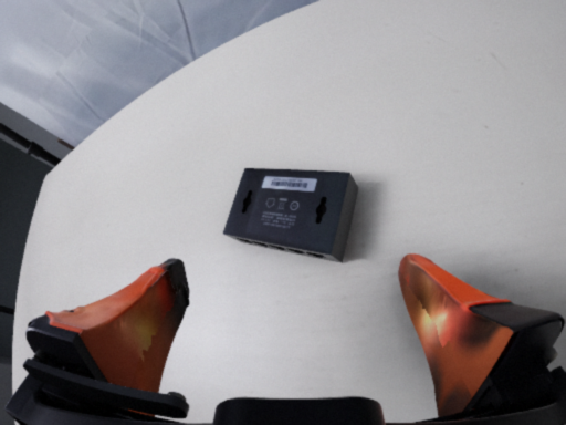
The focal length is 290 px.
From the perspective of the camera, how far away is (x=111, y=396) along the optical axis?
4.6 centimetres

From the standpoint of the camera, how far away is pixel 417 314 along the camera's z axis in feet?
0.35

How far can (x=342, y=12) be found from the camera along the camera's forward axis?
0.897 ft

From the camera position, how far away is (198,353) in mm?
203

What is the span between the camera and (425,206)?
6.53 inches

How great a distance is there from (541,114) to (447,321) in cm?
17.7

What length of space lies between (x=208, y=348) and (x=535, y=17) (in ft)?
1.38

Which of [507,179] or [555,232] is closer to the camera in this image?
[555,232]

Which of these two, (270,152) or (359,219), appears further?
(270,152)

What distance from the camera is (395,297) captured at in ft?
0.51

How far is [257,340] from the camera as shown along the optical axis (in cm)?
18.6

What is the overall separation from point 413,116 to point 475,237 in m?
0.10

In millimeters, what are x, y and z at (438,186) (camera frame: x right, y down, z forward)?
(98, -16, 166)

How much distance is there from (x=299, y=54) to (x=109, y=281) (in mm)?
330

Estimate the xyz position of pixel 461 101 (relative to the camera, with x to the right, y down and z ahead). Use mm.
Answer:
(131, -82, 175)

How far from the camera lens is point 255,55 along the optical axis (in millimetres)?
311

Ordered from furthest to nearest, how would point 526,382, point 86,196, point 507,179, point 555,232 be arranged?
point 86,196 → point 507,179 → point 555,232 → point 526,382
